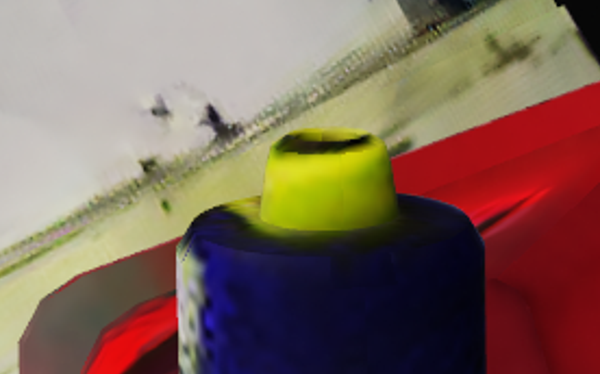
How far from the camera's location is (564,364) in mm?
463

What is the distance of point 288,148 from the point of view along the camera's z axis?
0.188 m

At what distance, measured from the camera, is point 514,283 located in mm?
478

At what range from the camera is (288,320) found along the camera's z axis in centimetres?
17.5

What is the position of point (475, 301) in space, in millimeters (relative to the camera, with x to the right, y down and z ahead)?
(26, 17, 186)

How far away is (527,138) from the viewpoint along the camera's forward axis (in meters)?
0.337

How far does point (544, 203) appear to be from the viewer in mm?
407

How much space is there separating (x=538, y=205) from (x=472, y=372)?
0.225 metres

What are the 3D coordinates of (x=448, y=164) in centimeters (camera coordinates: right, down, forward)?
(3.9, -0.6, 32.9)

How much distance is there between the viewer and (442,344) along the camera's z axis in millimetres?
180

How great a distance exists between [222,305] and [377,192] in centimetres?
2.9

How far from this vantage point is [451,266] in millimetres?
180

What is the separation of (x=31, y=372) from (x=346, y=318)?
0.133m

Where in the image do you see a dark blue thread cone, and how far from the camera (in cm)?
[355, 275], 17.4 cm
